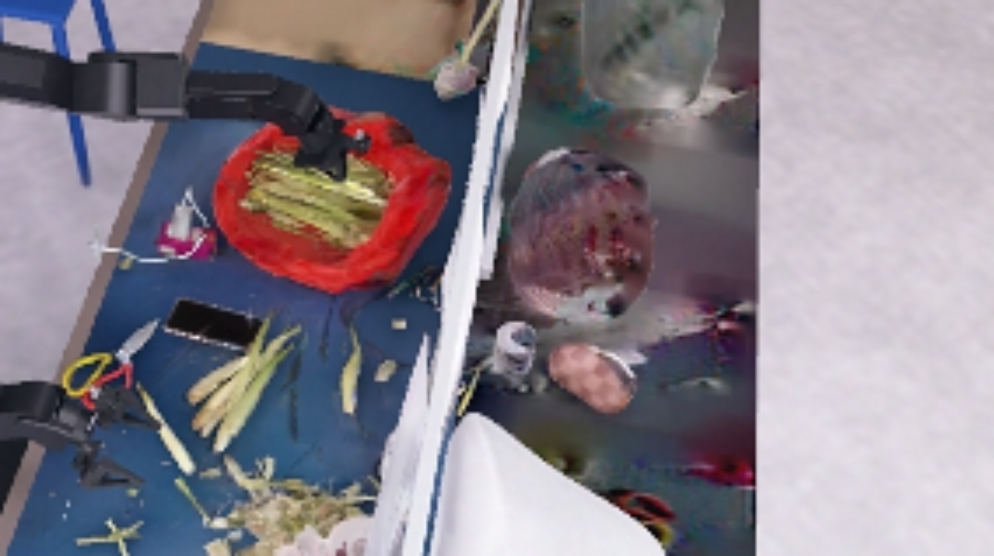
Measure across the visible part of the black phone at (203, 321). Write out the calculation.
Actual size ≈ 15.4 cm
Edge pixels: (172, 314), (258, 335)
Size in pixels = √((258 − 172)² + (335 − 314)²) = 89 px
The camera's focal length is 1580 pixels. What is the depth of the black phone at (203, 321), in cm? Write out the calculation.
Depth = focal length × actual size ÷ size in pixels = 1580 × 15.4 ÷ 89 = 273.4 cm
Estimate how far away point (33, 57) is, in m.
2.454
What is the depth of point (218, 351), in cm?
265.5
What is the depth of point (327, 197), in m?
2.807
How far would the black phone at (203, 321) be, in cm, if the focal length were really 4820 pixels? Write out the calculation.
Depth = focal length × actual size ÷ size in pixels = 4820 × 15.4 ÷ 89 = 834.0 cm
